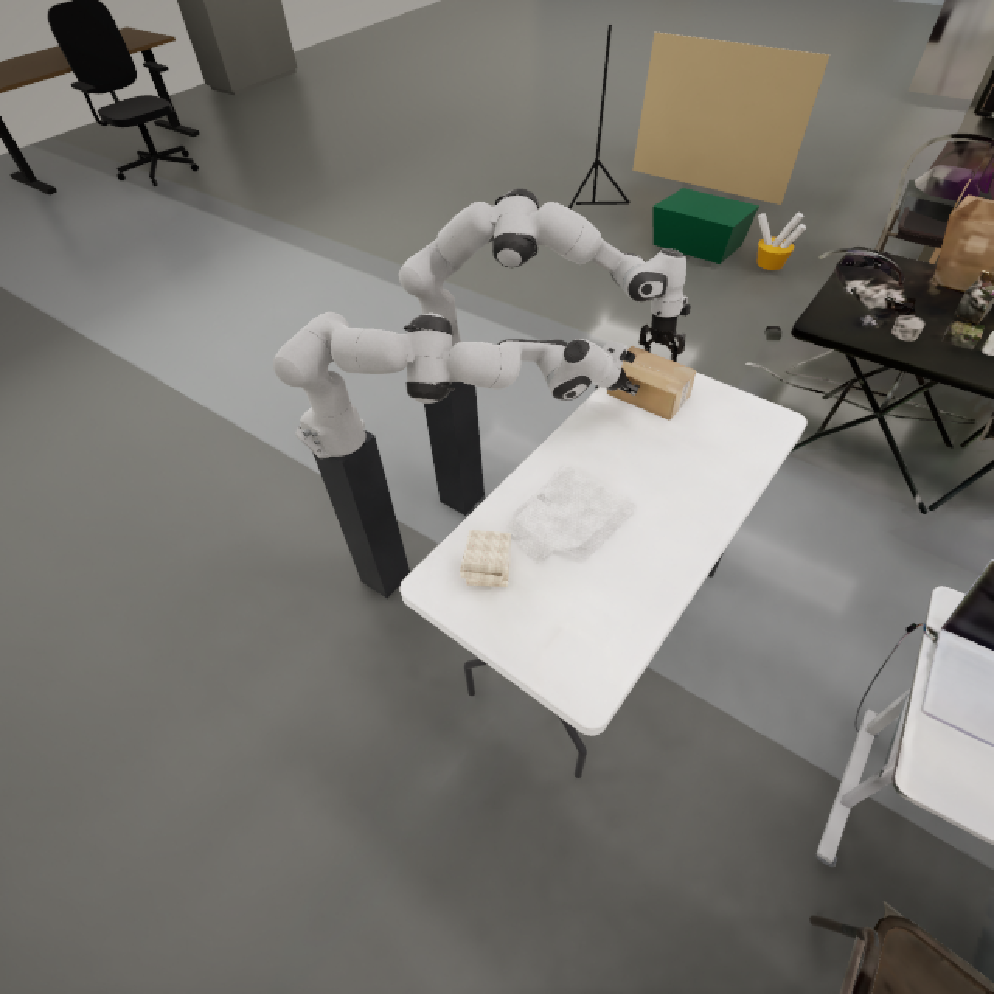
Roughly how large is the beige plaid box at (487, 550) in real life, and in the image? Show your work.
True size ≈ 10.5 cm
Endpoints: (466, 549), (509, 553)
Size in the image = √((509 − 466)² + (553 − 549)²) = 43 px
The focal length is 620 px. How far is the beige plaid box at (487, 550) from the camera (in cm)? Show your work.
Depth = focal length × true size / size in the image = 620 × 10.5 / 43 = 151.4 cm
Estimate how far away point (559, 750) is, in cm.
200.5
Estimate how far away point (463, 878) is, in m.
1.784
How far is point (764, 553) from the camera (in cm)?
247.4
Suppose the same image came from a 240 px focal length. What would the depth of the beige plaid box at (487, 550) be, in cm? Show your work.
Depth = focal length × true size / size in the image = 240 × 10.5 / 43 = 58.6 cm
